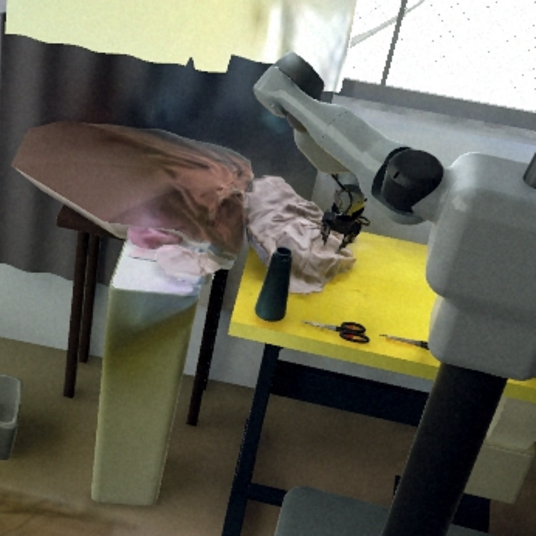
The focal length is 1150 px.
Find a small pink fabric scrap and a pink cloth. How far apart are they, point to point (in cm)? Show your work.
Small pink fabric scrap: pixel (189, 261), depth ≈ 273.6 cm
Pink cloth: pixel (141, 234), depth ≈ 282.3 cm
Difference in the image plane ≈ 13.3 cm
Depth difference = 282.3 - 273.6 = 8.7 cm
Distance = sqrt(difference in the image plane^2 + depth difference^2) = sqrt(13.3^2 + 8.7^2) = 15.9 cm
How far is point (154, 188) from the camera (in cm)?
284.6
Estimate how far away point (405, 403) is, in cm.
299.7
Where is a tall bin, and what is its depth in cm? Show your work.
Position in the image: (140, 327)
Opposite edges: (100, 394), (178, 401)
Apparent size = sqrt((178 - 100)^2 + (401 - 394)^2) = 78 px
True size ≈ 19.6 cm
Depth = focal length * true size / apparent size = 1150 * 19.6 / 78 = 289.0 cm
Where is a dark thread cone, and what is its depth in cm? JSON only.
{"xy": [278, 298], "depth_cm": 259.7}
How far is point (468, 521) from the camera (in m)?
3.10
